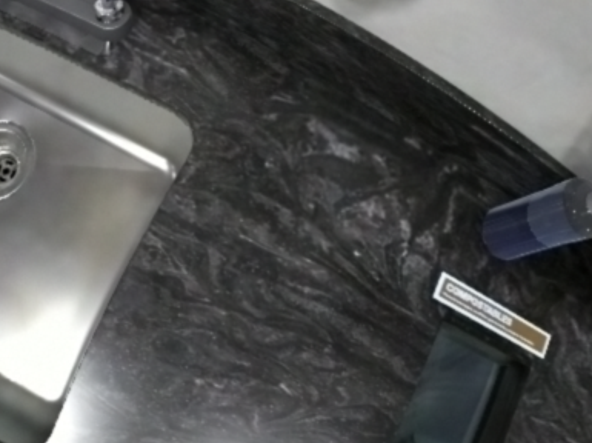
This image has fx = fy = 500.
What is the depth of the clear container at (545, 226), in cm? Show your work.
Actual size ≈ 6.1 cm
Edges: (534, 193), (551, 247)
Size in pixels = sqrt((551 - 534)^2 + (247 - 193)^2) = 57 px
Depth = focal length * actual size / size in pixels = 500 * 6.1 / 57 = 53.5 cm
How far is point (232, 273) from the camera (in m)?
0.495
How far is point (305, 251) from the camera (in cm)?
52.3
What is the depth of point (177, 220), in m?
0.481
